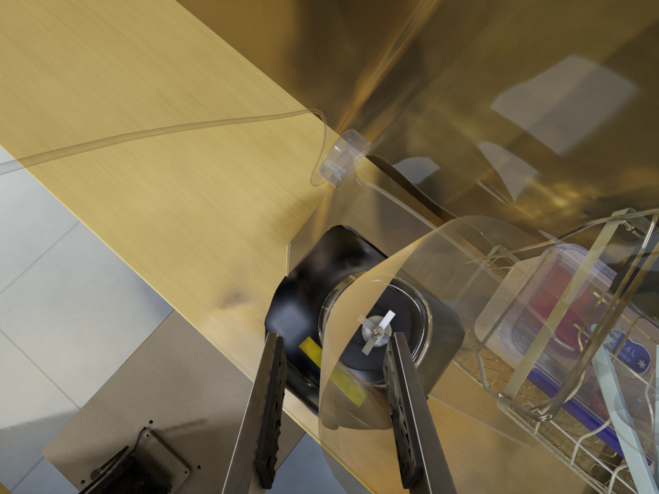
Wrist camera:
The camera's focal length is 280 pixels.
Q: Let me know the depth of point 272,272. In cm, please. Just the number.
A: 52.3
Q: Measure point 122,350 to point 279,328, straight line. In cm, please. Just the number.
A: 116.8
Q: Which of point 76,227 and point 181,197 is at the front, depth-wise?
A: point 181,197
